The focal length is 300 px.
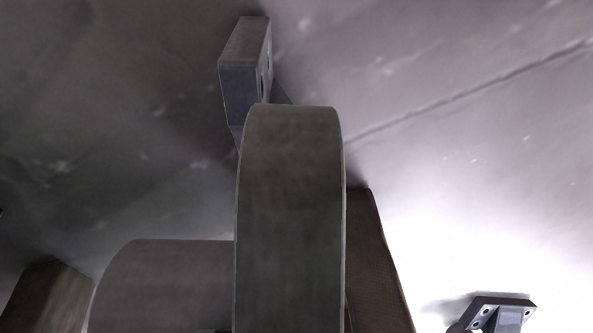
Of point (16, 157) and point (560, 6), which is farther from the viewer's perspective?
point (16, 157)

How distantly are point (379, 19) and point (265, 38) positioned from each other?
0.077 metres

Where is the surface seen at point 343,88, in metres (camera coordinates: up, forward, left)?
(0.054, 0.205, -0.033)

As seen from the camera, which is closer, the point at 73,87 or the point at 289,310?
the point at 289,310

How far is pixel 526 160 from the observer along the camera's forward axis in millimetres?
281

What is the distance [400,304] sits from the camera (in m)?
0.202

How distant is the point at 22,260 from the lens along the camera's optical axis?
290 millimetres

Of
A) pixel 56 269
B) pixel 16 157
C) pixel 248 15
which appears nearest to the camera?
pixel 248 15

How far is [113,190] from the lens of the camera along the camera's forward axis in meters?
0.243

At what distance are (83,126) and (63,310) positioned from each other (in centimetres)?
20.0

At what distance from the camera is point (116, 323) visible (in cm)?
9.6

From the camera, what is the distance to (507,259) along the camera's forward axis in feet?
1.398

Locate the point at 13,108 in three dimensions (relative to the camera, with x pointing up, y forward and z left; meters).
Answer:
(0.037, 0.186, 0.178)

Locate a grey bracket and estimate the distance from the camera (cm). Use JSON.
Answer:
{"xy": [304, 175], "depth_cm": 5.3}

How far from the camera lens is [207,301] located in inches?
3.85

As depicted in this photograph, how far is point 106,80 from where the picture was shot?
0.594 ft

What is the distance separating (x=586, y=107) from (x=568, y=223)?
0.209 meters

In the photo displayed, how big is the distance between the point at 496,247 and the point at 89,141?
472 millimetres
